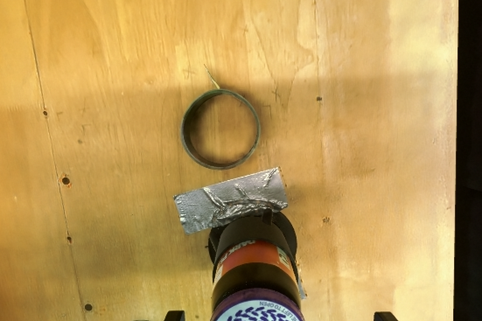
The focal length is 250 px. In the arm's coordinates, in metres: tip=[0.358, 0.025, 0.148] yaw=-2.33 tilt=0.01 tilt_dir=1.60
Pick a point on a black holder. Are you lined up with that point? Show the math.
Black holder: at (216, 210)
Where the gripper would land: (260, 207)
Gap right in the image ≈ -0.050 m
Gap up in the image ≈ -0.005 m
Image right, in the arm's axes = (cos(yaw), sin(yaw)) = (cos(-2.33), sin(-2.33)) = (-0.688, -0.725)
Image up, in the arm's axes = (-sin(yaw), cos(yaw)) = (0.725, -0.688)
Move = gap right × image right + gap up × image up = -0.050 × (-0.688, -0.725) + (-0.005) × (0.725, -0.688) = (0.031, 0.040) m
Target = tip + move = (0.358, 0.025) + (0.031, 0.040) = (0.389, 0.065) m
Length of the move = √(0.031² + 0.040²) = 0.051 m
Lined up (within 0.02 m)? 0.051 ≥ 0.02, so no
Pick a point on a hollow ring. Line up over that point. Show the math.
Hollow ring: at (194, 103)
Where the gripper would land: (260, 207)
Gap right in the image ≈ -0.066 m
Gap up in the image ≈ 0.114 m
Image right, in the arm's axes = (cos(yaw), sin(yaw)) = (cos(-2.33), sin(-2.33)) = (-0.688, -0.725)
Image up, in the arm's axes = (-sin(yaw), cos(yaw)) = (0.725, -0.688)
Move = gap right × image right + gap up × image up = -0.066 × (-0.688, -0.725) + 0.114 × (0.725, -0.688) = (0.128, -0.031) m
Target = tip + move = (0.358, 0.025) + (0.128, -0.031) = (0.486, -0.006) m
Length of the move = √(0.128² + (-0.031)²) = 0.132 m
Already lined up (within 0.02 m)? 0.132 ≥ 0.02, so no
